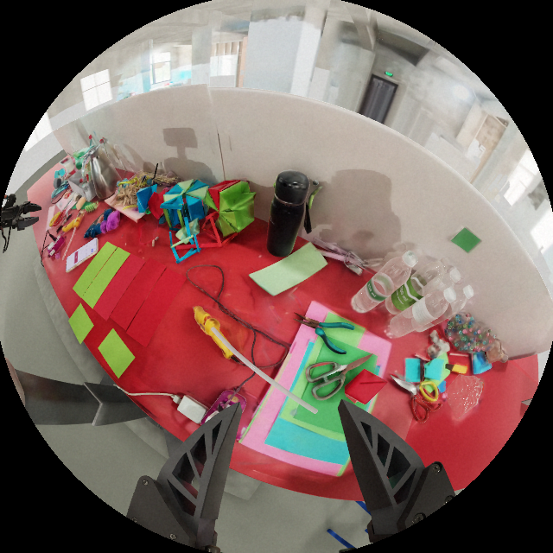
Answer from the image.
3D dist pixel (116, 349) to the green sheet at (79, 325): 7.0 inches
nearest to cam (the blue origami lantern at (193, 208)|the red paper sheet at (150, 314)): the red paper sheet
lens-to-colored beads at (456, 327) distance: 18.0 inches
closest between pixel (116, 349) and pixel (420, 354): pixel (116, 349)
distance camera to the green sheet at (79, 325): 13.5 inches
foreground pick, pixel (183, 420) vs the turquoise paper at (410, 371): pixel (183, 420)
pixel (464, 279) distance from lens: 13.9 inches
